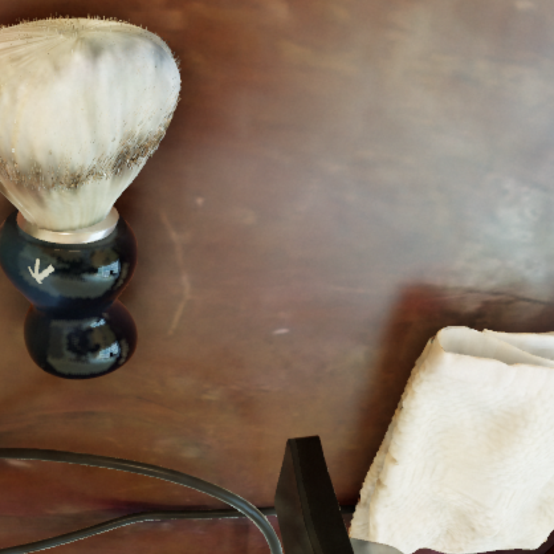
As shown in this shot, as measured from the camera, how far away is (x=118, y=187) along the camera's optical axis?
0.541 feet

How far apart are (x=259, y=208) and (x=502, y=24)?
3.89 inches

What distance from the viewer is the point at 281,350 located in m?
0.24

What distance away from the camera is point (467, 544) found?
0.30 m

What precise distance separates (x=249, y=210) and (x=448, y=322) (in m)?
0.10

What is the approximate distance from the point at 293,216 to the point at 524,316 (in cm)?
11.3

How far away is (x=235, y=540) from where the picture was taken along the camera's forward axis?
0.31 metres

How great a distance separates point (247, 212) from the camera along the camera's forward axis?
21.0 cm

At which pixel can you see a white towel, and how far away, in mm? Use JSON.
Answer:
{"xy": [484, 419], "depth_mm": 248}

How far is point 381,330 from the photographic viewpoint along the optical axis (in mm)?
248

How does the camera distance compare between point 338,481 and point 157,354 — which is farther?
point 338,481

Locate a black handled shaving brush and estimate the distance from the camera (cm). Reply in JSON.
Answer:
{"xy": [76, 151], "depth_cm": 13.9}

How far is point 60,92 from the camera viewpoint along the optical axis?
0.430 feet

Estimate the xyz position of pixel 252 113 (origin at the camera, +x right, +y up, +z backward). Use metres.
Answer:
(-0.006, 0.048, -0.191)

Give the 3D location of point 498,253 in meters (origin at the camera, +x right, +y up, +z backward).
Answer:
(0.084, 0.008, -0.239)

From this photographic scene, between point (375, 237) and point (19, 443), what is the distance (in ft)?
0.54

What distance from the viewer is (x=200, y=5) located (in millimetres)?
170
